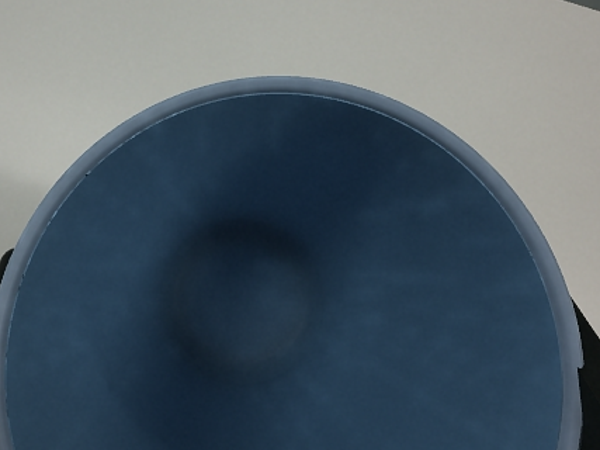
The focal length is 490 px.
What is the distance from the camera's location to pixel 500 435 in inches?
3.14

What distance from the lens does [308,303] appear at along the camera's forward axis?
166 millimetres

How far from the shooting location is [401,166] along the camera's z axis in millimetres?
83

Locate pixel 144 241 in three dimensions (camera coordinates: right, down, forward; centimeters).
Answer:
(-3.9, 0.4, 11.9)

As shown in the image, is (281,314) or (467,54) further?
(467,54)

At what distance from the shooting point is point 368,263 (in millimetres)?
127

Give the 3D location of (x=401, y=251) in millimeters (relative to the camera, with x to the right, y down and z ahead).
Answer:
(20, 5, 108)

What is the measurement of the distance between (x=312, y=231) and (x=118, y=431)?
3.02 inches

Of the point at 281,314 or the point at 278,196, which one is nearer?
the point at 278,196

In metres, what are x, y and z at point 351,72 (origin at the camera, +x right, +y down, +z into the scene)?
(0.031, -0.096, 0.311)

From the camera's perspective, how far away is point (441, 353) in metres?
0.100

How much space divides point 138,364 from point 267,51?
23.3cm

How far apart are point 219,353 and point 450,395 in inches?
3.38

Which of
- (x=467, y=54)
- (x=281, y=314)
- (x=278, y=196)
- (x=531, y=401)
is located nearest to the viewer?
(x=531, y=401)

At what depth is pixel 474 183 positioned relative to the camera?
0.072 metres

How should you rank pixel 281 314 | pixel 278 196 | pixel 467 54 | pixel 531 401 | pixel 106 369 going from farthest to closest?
pixel 467 54 → pixel 281 314 → pixel 278 196 → pixel 106 369 → pixel 531 401

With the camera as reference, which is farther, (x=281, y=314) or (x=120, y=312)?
(x=281, y=314)

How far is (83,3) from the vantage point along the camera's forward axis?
11.19 inches

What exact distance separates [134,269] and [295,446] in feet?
0.188

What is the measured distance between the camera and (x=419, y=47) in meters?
0.320

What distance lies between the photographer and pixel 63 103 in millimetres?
278

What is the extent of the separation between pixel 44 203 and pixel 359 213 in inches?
2.81
